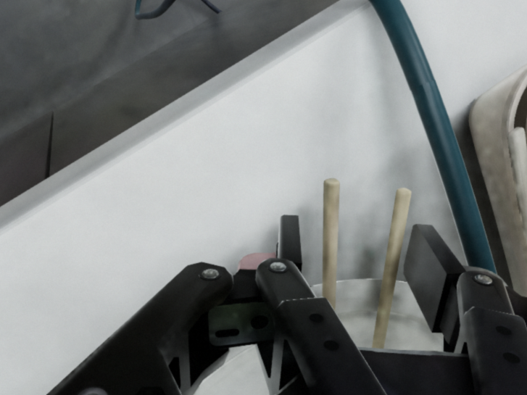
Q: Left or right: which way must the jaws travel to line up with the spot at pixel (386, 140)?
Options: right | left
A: right
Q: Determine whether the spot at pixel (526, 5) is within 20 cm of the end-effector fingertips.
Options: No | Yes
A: Yes
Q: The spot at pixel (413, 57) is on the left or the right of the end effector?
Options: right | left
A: right
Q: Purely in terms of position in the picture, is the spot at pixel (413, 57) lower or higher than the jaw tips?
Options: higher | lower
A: higher
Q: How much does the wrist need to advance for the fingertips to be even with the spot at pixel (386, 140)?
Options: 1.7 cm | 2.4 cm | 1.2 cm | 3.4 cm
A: 3.4 cm
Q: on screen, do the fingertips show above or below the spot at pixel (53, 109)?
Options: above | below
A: below
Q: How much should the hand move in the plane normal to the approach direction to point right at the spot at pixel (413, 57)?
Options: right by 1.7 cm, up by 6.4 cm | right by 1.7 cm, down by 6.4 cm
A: right by 1.7 cm, up by 6.4 cm
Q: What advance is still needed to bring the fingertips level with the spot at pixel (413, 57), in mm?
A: 10 mm.
